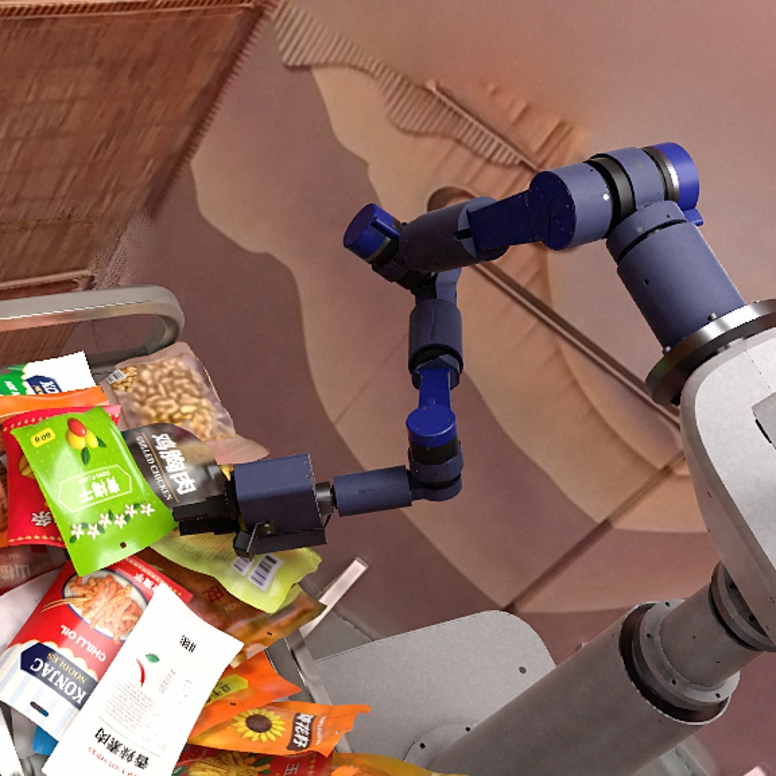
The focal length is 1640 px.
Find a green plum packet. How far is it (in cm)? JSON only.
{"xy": [94, 492], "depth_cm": 182.3}
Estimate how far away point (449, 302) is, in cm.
197.9
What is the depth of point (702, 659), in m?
1.889
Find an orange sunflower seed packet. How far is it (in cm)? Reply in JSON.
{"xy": [301, 736], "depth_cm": 180.4}
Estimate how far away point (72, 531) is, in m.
1.789
